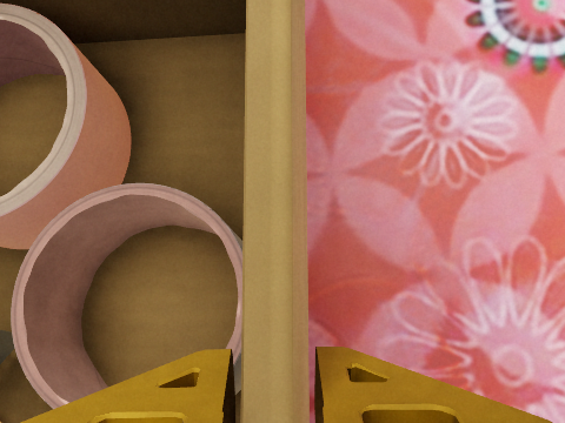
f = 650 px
what depth is point (516,38) at
In cm, please. No need to be exact.
=> roughly 28 cm
Looking at this photo, is point (104,38) or point (533,384) farther from where the picture was taken?
=> point (104,38)
Of the two, point (112,76) and the thin pink tape roll at (45,356), which one is farther back?
=> point (112,76)
Tell me how far into the scene point (223,172) sits, measured from the camera. In cm, please. No need to be exact.
=> roughly 28 cm
